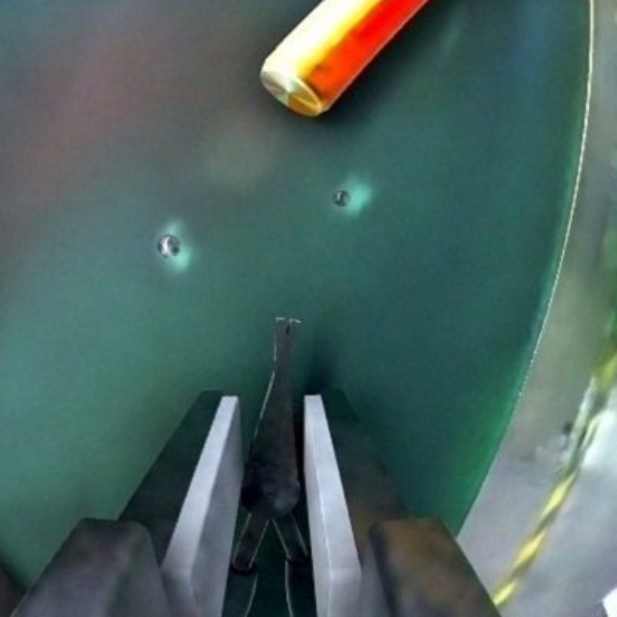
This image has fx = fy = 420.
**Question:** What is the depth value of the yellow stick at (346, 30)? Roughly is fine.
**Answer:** approximately 3 inches

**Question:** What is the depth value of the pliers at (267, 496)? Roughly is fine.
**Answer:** approximately 3 inches

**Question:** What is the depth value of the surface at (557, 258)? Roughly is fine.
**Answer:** approximately 4 inches

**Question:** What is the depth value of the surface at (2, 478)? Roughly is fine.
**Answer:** approximately 4 inches

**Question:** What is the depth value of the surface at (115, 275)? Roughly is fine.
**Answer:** approximately 4 inches

